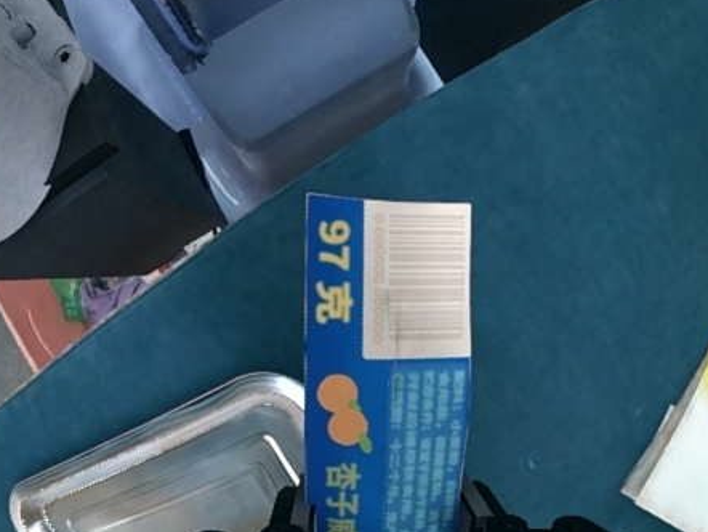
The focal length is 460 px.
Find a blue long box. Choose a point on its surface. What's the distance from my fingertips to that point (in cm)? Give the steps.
Where the fingertips would meet: pixel (382, 502), depth ~ 14.6 cm
Blue long box: pixel (364, 462), depth ~ 12.5 cm
Ahead = object depth - fingertip depth = 12.5 - 14.6 = -2.1 cm
Right of the fingertips ~ -0.8 cm
Down from the fingertips ~ -2.5 cm
Straight-line distance = sqrt(ahead**2 + right**2 + down**2) = sqrt((-2.1)**2 + (-0.8)**2 + (-2.5)**2) = 3.4 cm
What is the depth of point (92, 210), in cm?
29.4
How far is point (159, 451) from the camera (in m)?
0.26
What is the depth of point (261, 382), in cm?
24.3
